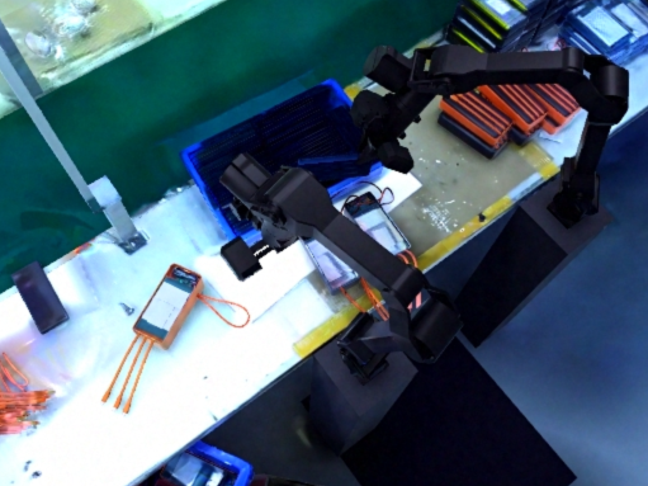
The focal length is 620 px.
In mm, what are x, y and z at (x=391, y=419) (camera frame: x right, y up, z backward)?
(198, -521, -1848)

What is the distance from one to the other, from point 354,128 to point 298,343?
1.497 feet

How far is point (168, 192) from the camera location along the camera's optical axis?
1304 millimetres

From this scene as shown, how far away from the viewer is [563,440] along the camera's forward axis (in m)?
1.842

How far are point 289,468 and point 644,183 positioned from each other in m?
1.556

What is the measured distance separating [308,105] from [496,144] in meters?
0.409

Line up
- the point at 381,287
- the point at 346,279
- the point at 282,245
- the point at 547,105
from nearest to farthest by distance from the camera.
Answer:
the point at 381,287 < the point at 282,245 < the point at 346,279 < the point at 547,105

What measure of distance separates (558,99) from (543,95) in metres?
0.033

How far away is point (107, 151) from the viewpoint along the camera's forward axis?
1340 millimetres

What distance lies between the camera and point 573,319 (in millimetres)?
1998

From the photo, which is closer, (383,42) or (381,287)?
(381,287)

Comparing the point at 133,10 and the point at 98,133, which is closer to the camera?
the point at 98,133

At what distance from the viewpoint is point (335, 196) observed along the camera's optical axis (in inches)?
50.90

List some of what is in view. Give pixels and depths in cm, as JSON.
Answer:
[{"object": "blue tray", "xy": [189, 168], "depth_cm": 125.0}]

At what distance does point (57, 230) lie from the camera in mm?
1259

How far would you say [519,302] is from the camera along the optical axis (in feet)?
5.097

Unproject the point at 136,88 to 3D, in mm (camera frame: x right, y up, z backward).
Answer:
(-431, 355, -1412)

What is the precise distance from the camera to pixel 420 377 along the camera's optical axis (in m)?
1.903
